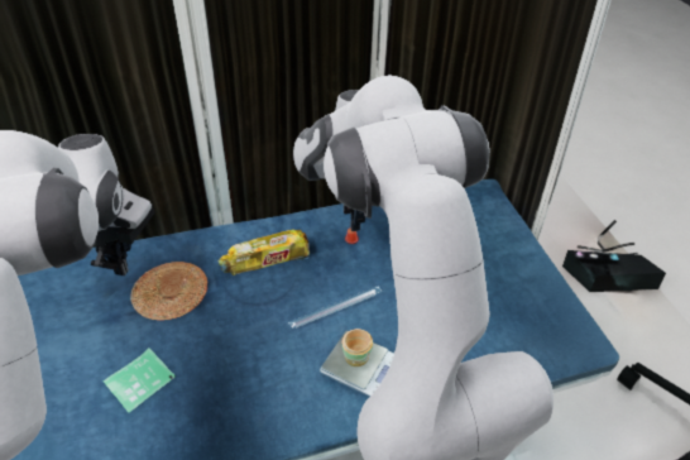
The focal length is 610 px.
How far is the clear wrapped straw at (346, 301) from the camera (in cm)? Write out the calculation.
Physical size ≈ 20.7 cm
Endpoints: (290, 325), (380, 288)
Apparent size = √((380 - 290)² + (325 - 288)²) = 97 px
Depth = focal length · physical size / apparent size = 610 · 20.7 / 97 = 130.2 cm
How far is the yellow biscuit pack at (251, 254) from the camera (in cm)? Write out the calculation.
Physical size ≈ 19.7 cm
Endpoints: (218, 262), (308, 242)
Apparent size = √((308 - 218)² + (262 - 242)²) = 92 px
Depth = focal length · physical size / apparent size = 610 · 19.7 / 92 = 130.6 cm
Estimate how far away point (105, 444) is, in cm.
104.6
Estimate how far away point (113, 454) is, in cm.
103.4
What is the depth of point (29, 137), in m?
0.758
